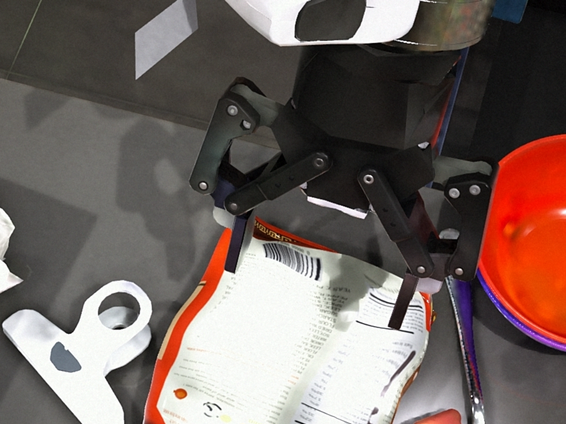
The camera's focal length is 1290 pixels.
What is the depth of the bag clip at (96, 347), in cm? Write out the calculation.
Real span ≈ 7.8 cm
Endpoints: (51, 387), (150, 302)
Span in the image = √((150 − 51)² + (387 − 302)²) = 130 px
Distance = focal length × real span ÷ span in the image = 1290 × 7.8 ÷ 130 = 77.4 cm
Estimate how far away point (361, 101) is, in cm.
58.5
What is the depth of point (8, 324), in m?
0.780
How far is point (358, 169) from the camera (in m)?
0.629
